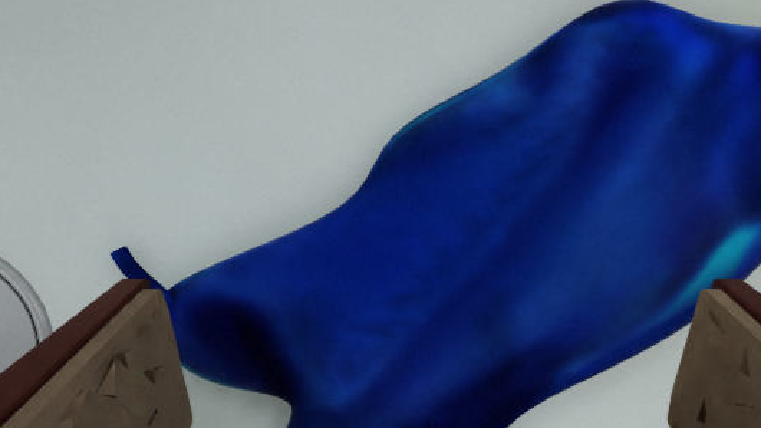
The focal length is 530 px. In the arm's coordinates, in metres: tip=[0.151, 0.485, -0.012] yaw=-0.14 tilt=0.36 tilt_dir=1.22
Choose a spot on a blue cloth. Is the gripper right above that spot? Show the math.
Blue cloth: at (407, 316)
Where the gripper would land: (403, 290)
Error right in the picture ≈ 0.000 m
Error up in the picture ≈ -0.007 m
Picture right, in the arm's axes = (cos(yaw), sin(yaw)) = (cos(-0.14), sin(-0.14)) = (0.990, -0.140)
Picture up, in the arm's axes = (-sin(yaw), cos(yaw)) = (0.140, 0.990)
Move = error right × picture right + error up × picture up = 0.000 × (0.990, -0.140) + (-0.007) × (0.140, 0.990) = (-0.001, -0.007) m
Goal = tip + move = (0.151, 0.485) + (-0.001, -0.007) = (0.150, 0.478) m
Distance to move = √((-0.001)² + (-0.007)²) = 0.007 m
Lined up (within 0.02 m)? 0.007 < 0.02, so yes
